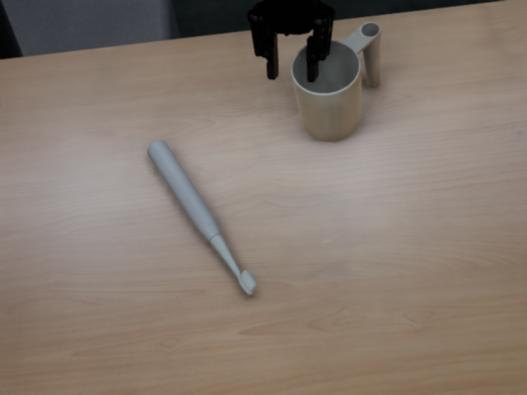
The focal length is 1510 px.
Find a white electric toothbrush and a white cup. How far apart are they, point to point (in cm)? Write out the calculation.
White electric toothbrush: at (179, 178), depth ≈ 164.2 cm
White cup: at (329, 95), depth ≈ 159.2 cm
Offset across the image ≈ 18.4 cm
Depth offset = 164.2 - 159.2 = 5.0 cm
Straight-line distance = √(offset across the image² + depth offset²) = √(18.4² + 5.0²) = 19.1 cm
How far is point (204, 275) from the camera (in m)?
1.599
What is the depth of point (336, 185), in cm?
164.3
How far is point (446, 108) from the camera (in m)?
1.683
